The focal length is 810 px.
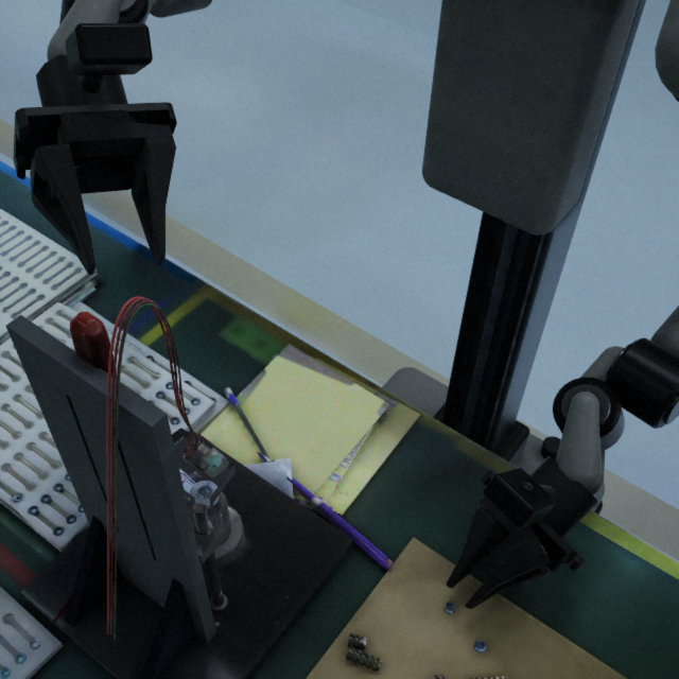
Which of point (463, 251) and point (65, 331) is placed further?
point (463, 251)

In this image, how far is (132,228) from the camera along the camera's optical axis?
7.378ft

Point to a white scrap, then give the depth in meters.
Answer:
[280, 484], 0.807 meters

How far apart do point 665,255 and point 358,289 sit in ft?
2.822

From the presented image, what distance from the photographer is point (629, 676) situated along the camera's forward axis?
2.306 feet

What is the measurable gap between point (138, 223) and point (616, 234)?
4.393ft

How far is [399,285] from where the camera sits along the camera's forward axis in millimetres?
2125

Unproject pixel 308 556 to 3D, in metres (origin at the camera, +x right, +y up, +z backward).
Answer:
(-0.029, -0.201, -0.752)

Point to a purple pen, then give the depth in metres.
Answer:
(334, 517), 0.782 metres

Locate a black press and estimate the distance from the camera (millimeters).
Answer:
[178,573], 613 millimeters

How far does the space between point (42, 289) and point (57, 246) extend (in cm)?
7.5

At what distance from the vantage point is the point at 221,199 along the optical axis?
2341mm

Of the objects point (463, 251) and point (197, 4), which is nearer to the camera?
point (197, 4)

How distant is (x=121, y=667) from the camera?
0.681 m

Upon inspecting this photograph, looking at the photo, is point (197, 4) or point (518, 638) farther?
point (197, 4)

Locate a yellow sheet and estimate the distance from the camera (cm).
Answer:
(302, 404), 87.1 cm

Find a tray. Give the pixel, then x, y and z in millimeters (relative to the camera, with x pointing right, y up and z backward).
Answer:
(86, 286), at (-306, 63, -982)

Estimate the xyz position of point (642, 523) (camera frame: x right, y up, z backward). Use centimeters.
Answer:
(62.5, -38.0, -167.8)

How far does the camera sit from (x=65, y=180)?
50.9 cm

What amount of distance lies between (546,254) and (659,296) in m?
1.200

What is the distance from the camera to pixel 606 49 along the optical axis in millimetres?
728

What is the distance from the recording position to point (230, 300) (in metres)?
0.991
